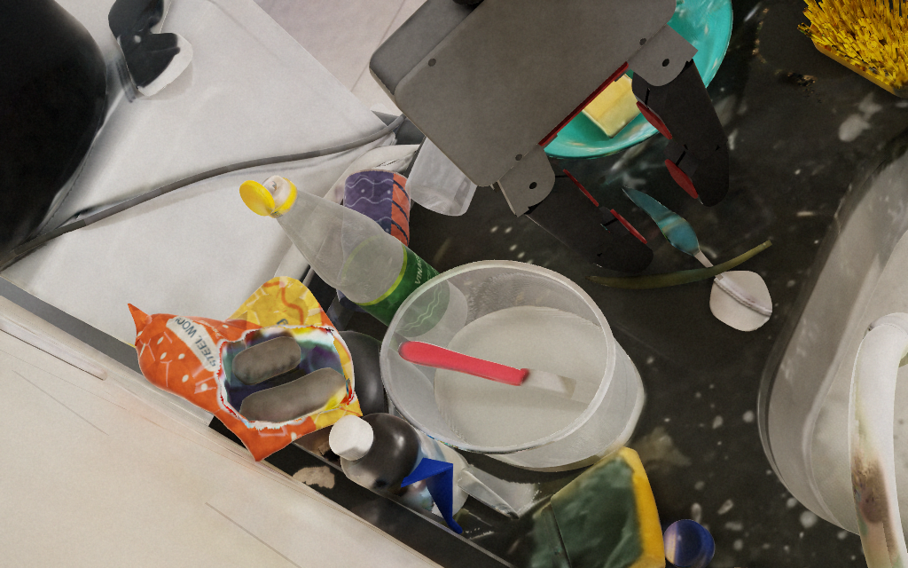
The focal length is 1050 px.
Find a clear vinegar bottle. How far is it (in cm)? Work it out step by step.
Pixel: (384, 284)
Edges: (328, 284), (376, 222)
Span in the image = √((376 − 328)² + (284 − 222)²) = 78 px
Actual span ≈ 6.3 cm
Depth = focal length × actual span / span in the image = 1050 × 6.3 / 78 = 84.8 cm
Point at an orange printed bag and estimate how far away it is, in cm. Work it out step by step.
Pixel: (252, 382)
Edges: (160, 388), (351, 354)
Span in the image = √((351 − 160)² + (388 − 354)²) = 194 px
Actual span ≈ 14.7 cm
Depth = focal length × actual span / span in the image = 1050 × 14.7 / 194 = 79.6 cm
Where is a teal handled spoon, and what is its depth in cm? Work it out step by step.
Pixel: (748, 306)
Edges: (710, 300), (771, 300)
Span in the image = 771 − 710 = 61 px
Actual span ≈ 4.7 cm
Depth = focal length × actual span / span in the image = 1050 × 4.7 / 61 = 80.9 cm
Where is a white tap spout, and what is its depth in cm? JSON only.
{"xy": [876, 428], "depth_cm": 44.1}
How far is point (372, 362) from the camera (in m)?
0.852
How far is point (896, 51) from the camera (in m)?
0.801
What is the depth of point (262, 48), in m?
1.017
